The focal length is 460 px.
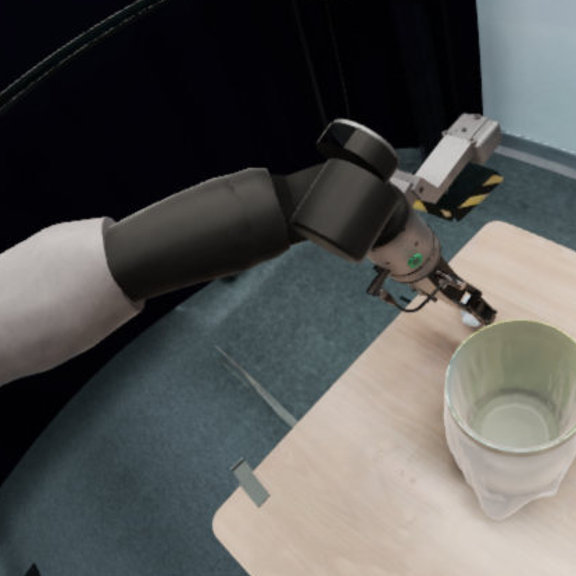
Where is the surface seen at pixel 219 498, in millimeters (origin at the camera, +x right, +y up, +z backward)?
(-203, -561, -1169)

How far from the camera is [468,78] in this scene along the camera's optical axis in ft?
4.545

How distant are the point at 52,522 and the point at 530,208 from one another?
201.0 cm

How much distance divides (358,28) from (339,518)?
5.224 ft

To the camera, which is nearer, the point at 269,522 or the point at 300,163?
the point at 269,522

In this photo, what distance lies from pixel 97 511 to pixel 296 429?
1115 mm

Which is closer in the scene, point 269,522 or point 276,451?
point 269,522

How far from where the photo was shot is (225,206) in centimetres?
29.0

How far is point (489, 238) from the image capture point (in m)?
0.644

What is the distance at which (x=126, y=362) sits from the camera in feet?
5.575

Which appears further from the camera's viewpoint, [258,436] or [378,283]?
[258,436]

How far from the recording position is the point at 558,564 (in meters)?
0.327

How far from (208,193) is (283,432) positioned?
41.17 inches

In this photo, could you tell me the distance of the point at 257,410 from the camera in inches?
51.99

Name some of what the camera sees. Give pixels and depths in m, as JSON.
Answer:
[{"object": "tabletop bin", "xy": [541, 414], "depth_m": 0.430}]

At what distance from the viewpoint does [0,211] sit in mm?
1061

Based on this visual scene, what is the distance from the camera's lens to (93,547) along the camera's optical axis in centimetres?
121.4

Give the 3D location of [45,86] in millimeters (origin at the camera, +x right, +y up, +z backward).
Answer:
(-621, 516, -1001)
